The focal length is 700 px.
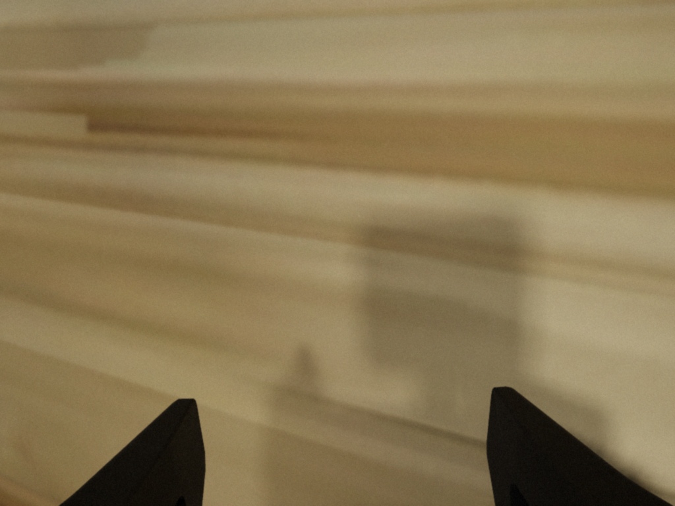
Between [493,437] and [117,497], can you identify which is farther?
[493,437]

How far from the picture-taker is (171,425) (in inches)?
3.84

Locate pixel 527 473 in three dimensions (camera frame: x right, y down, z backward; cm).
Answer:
(2.5, 2.9, -9.1)

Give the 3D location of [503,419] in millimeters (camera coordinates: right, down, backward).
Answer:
(24, 24, -102)

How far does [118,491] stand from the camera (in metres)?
0.079

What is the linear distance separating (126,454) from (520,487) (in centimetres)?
5.2

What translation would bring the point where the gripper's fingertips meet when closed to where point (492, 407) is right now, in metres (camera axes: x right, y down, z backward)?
(0.023, -0.003, 0.003)

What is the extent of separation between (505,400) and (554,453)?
18mm

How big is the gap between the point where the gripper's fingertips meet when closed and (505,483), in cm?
2.6

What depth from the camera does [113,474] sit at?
0.273 ft

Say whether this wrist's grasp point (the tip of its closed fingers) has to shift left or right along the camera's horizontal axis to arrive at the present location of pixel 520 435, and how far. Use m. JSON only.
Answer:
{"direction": "right", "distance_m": 0.023}

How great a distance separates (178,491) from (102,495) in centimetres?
1.9

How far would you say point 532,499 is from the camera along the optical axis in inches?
3.52

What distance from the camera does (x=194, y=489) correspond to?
107 millimetres

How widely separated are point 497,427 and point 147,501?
53mm

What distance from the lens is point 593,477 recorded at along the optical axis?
0.078 m

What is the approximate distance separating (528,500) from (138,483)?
1.94 inches

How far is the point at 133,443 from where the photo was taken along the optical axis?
0.301 feet

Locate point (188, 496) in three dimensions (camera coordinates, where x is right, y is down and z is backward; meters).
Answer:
(-0.022, 0.036, -0.103)

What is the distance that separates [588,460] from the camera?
0.082m

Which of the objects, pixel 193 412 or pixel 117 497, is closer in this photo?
pixel 117 497

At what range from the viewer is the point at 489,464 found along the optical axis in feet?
0.373
